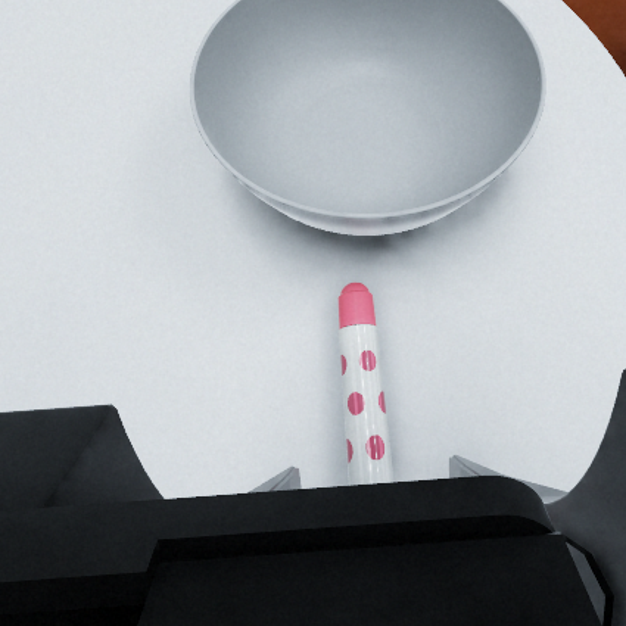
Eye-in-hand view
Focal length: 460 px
<question>Which is the far one, the polka dot tube at <374, 452> or the gray bowl at <445, 83>? Answer in a sentence.</question>
<answer>Of the pair the polka dot tube at <374, 452> and the gray bowl at <445, 83>, the one farther out is the gray bowl.</answer>
<question>The surface at <371, 355> vs the surface at <16, 373>, which is nearer the lens? Answer in a sentence.</question>
<answer>Between the surface at <371, 355> and the surface at <16, 373>, the one that comes first in depth is the surface at <371, 355>.</answer>
<question>How far into the scene is the surface at <148, 165>, counting from the camera? Answer in a sentence.</question>
<answer>The distance between the lens and the surface at <148, 165> is 27.1 centimeters.</answer>
<question>Which lies at the greater depth: the surface at <379, 33> or the surface at <92, 13>? Answer in a sentence.</question>
<answer>When the surface at <379, 33> and the surface at <92, 13> are compared by camera distance, the farther is the surface at <92, 13>.</answer>
<question>What depth does the camera see the surface at <171, 153> at? Answer in a sentence.</question>
<answer>The distance between the lens and the surface at <171, 153> is 27.1 centimeters.</answer>
<question>Can you tell how far the surface at <139, 84> is from the camera? Answer in a sentence.</question>
<answer>The camera sees the surface at <139, 84> at a depth of 28.8 centimeters.</answer>
